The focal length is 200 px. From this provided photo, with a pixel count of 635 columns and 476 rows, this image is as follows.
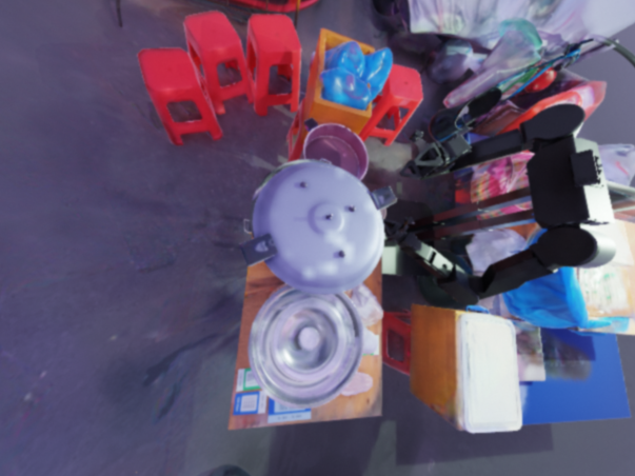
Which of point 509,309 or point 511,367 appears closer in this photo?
point 511,367

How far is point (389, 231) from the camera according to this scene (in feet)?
2.80

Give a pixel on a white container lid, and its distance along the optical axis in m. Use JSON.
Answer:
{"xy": [477, 370], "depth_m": 0.957}

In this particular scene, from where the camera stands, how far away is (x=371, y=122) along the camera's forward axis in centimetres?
172.4

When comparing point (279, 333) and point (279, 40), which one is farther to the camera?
point (279, 40)

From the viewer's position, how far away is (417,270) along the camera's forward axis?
5.194ft

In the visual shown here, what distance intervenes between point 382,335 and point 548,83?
204.7 centimetres

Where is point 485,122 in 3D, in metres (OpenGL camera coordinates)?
(1.326, 0.911, -1.609)

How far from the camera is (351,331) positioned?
593 mm

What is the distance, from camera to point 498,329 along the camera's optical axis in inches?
41.02

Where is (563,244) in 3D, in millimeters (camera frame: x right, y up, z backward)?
(729, -20, -619)

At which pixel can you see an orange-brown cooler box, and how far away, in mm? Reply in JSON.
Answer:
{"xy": [431, 368], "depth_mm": 1079}

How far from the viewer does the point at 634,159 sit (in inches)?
49.07

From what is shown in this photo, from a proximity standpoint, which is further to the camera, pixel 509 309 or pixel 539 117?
pixel 509 309

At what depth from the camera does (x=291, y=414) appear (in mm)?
767

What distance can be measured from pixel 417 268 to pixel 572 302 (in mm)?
741

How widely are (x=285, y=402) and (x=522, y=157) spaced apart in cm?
166.5

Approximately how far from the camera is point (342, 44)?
94.9cm

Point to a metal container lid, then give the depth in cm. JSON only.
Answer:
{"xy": [293, 326], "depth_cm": 56.1}

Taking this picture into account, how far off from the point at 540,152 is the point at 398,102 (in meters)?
1.15

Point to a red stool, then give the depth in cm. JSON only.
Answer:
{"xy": [159, 76], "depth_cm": 110.2}

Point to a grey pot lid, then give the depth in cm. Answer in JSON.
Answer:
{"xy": [303, 239], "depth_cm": 46.0}
